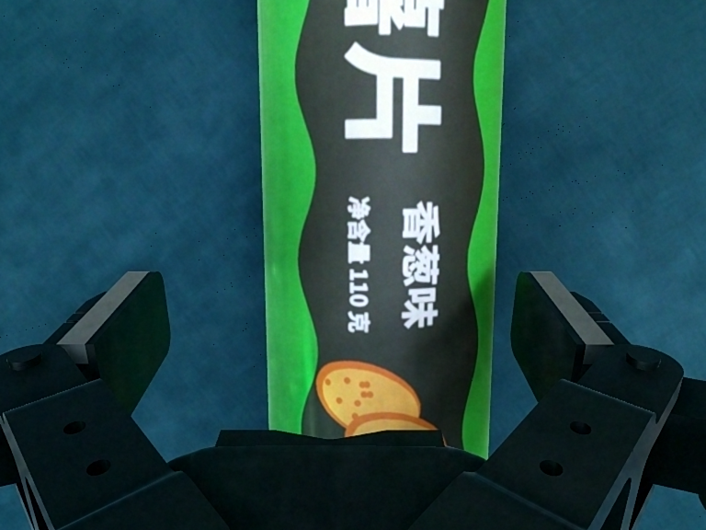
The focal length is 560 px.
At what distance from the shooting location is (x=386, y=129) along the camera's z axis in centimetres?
12.5

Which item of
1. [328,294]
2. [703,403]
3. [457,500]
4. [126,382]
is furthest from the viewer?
[328,294]

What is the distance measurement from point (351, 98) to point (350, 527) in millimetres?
92

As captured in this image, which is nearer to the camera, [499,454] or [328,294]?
[499,454]

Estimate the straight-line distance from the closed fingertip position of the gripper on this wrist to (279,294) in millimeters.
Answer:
16

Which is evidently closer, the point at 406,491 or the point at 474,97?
the point at 406,491

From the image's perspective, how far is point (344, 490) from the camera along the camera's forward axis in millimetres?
66

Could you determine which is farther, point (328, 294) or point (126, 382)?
point (328, 294)

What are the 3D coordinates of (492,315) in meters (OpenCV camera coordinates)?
(0.038, 0.014, 0.152)

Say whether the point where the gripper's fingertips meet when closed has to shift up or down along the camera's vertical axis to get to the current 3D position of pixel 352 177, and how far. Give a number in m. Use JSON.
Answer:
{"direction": "up", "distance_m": 0.028}

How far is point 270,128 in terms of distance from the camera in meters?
0.140

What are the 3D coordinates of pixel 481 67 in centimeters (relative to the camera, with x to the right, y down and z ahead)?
(3.0, -4.7, 13.1)

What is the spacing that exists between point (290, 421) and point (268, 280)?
3.8cm

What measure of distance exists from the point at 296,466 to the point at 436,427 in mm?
76

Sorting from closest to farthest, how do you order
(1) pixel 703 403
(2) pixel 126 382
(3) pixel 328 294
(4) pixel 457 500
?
(4) pixel 457 500 → (1) pixel 703 403 → (2) pixel 126 382 → (3) pixel 328 294

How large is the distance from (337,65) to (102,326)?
0.074 meters

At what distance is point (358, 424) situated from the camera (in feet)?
0.448

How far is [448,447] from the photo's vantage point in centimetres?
7.4

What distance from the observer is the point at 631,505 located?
7.6 cm

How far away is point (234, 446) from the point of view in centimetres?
7.4

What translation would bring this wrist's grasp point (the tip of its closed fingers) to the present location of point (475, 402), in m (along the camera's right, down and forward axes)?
(0.035, 0.028, 0.004)

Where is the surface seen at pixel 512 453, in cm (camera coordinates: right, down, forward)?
(1.8, 2.1, 6.4)

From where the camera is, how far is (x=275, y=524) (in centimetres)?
6.2

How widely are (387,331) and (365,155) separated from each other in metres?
0.042

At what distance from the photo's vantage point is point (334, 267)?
5.20 inches

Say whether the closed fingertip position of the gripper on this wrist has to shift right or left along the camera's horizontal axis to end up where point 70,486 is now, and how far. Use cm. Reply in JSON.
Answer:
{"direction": "left", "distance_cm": 2.7}

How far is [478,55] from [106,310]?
99 mm
